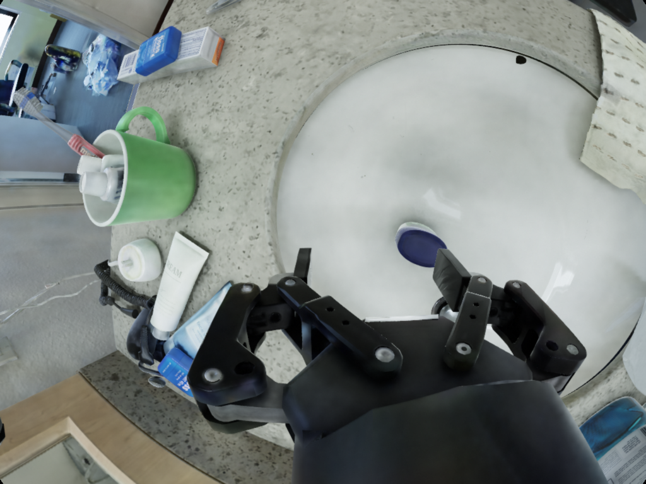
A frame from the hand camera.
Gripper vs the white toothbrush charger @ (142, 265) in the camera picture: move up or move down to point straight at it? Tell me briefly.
Move down in the image.

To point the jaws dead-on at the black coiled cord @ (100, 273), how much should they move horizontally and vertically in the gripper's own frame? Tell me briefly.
Go 32 centimetres left and 7 centimetres down.

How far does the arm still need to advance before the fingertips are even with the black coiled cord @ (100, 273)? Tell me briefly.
7 centimetres from the fingertips.

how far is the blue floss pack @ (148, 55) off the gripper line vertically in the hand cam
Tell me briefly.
Should be 17 centimetres up.

